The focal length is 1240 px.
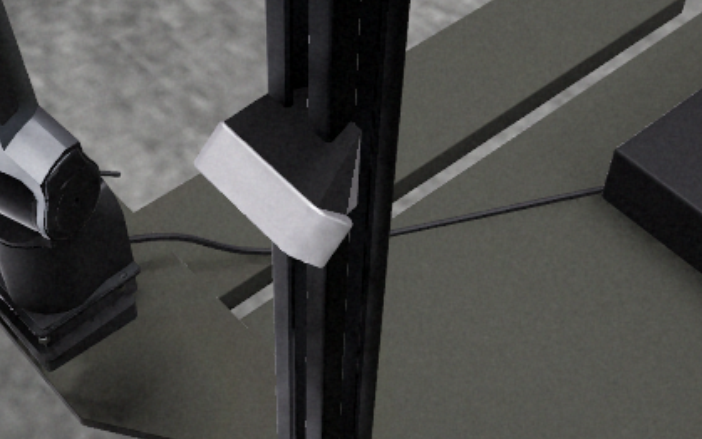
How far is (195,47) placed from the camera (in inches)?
90.21

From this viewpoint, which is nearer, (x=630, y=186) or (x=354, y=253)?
(x=354, y=253)

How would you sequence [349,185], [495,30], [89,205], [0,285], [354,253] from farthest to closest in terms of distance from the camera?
[495,30] > [0,285] > [89,205] > [354,253] > [349,185]

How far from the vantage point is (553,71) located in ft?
3.895

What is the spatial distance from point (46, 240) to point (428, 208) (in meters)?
0.354

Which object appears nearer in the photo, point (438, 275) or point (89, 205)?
point (89, 205)

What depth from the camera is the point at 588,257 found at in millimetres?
1042

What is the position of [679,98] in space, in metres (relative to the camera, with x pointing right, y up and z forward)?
(0.307, 0.114, 1.169)

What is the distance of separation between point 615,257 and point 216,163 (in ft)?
1.999

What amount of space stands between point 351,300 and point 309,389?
0.061m

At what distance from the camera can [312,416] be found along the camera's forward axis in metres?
0.651

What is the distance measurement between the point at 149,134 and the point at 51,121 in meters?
1.346

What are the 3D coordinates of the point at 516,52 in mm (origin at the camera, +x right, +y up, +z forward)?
(160, 161, 1202)

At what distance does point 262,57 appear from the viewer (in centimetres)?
227.9

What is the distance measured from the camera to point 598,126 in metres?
1.141

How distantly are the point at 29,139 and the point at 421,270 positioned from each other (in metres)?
0.365

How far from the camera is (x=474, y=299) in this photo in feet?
3.315

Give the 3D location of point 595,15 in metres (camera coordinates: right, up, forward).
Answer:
(0.243, 0.202, 1.240)

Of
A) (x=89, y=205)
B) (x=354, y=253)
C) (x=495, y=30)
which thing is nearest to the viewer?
(x=354, y=253)

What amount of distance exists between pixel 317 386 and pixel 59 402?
1.253m

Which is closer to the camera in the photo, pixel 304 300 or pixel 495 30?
pixel 304 300

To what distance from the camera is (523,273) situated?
102.9 centimetres

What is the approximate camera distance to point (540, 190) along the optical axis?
42.87 inches
